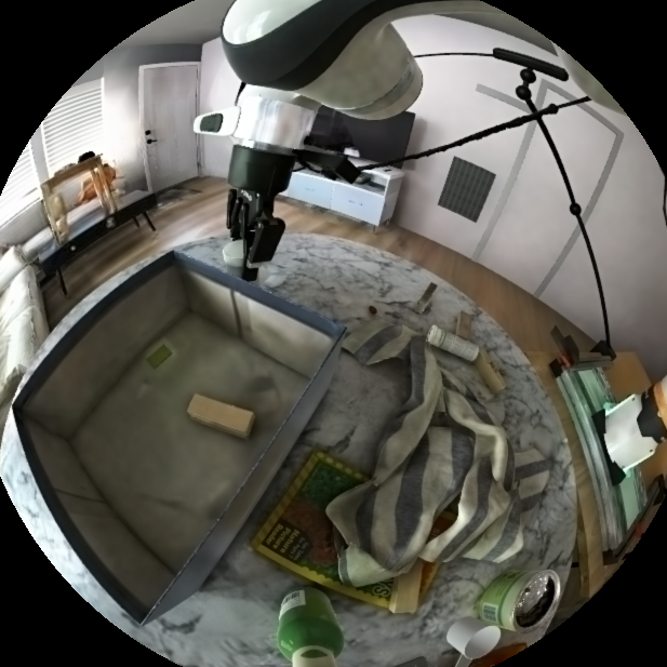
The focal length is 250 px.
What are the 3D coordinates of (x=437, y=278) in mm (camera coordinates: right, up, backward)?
(237, 127, -533)

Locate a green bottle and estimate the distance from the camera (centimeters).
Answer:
(308, 609), 10.4 centimeters

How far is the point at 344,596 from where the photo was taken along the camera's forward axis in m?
0.154

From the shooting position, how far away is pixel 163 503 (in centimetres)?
18.6

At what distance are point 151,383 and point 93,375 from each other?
0.091 m

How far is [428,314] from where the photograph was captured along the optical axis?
0.444 meters

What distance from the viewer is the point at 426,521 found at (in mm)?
177

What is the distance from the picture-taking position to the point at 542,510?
210 millimetres

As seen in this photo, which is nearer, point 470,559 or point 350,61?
point 350,61

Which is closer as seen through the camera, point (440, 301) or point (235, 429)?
point (235, 429)

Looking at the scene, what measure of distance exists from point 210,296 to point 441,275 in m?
2.031

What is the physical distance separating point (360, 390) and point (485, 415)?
170 millimetres

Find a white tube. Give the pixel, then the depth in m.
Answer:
(469, 348), 0.363 m

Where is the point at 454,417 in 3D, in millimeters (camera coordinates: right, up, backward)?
(147, -103, -270)

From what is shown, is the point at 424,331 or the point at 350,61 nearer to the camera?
the point at 350,61

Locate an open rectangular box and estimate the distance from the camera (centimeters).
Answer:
(117, 416), 23.4 centimeters

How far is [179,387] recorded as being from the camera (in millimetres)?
282

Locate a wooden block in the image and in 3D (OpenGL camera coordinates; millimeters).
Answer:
[198,404], at (-151, -79, -245)

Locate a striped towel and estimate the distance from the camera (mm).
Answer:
(440, 463), 227 mm

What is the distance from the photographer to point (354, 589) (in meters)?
0.154

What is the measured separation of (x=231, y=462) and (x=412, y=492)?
19.4 cm

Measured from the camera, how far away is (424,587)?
0.508ft
